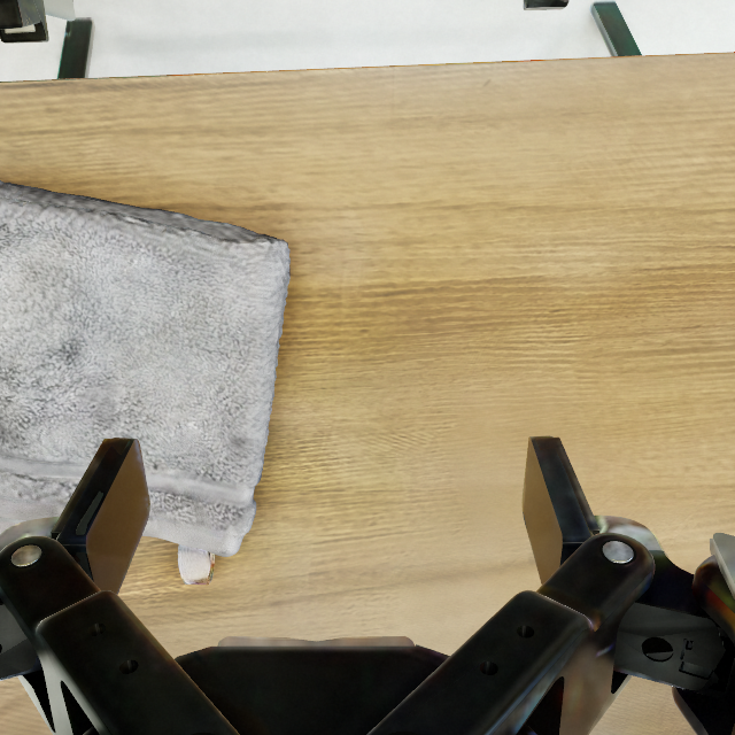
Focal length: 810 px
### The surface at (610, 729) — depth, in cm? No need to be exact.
55 cm.

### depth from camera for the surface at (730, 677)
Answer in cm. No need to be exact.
13 cm.

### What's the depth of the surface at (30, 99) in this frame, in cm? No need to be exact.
37 cm.

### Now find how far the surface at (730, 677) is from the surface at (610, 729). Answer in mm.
471 mm.

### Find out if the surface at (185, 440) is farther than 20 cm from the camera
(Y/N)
Y.

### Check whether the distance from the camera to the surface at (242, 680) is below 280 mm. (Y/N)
Y.

